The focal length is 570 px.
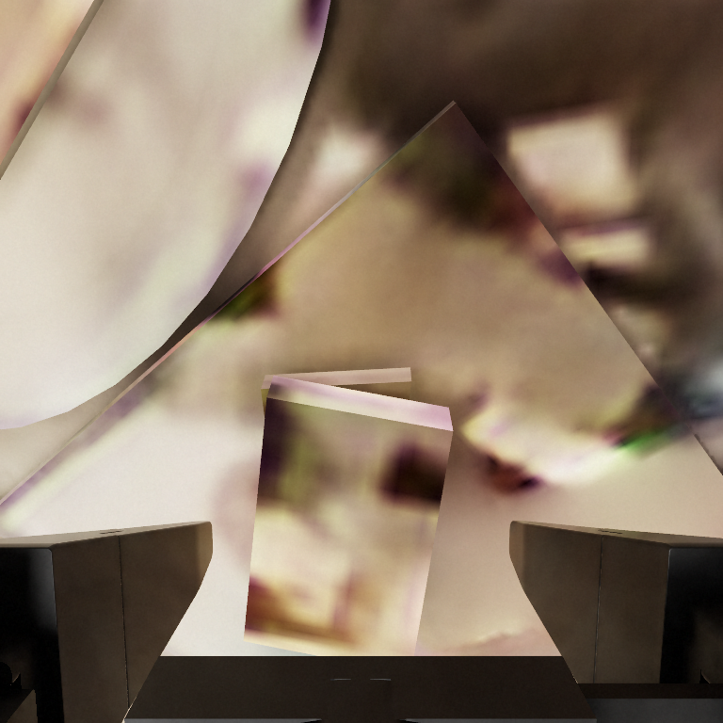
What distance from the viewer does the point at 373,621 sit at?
0.201m

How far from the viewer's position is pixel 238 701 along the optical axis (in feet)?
0.199

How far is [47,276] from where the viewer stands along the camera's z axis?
0.578ft

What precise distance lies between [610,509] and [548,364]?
0.229 ft

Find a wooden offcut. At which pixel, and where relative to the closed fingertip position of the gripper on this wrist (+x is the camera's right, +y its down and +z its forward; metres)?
(331, 496), offset (-0.009, -0.009, 0.007)

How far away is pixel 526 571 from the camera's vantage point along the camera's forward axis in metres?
0.149

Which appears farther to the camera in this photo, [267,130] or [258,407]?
[258,407]

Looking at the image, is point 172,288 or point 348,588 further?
point 348,588

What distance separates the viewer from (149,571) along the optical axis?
0.410 feet

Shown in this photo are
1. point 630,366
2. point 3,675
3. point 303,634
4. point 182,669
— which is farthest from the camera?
point 303,634

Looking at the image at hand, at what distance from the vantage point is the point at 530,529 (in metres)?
0.146

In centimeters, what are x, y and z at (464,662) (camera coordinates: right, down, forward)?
(1.2, 3.5, 6.7)

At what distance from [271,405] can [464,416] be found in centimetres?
7.0

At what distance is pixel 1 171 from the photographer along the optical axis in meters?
0.158

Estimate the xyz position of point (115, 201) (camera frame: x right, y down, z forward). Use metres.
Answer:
(-0.070, -0.046, 0.164)

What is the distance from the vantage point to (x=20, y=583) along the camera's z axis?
9.4cm

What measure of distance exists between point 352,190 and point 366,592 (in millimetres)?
130

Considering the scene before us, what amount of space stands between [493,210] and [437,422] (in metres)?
0.061
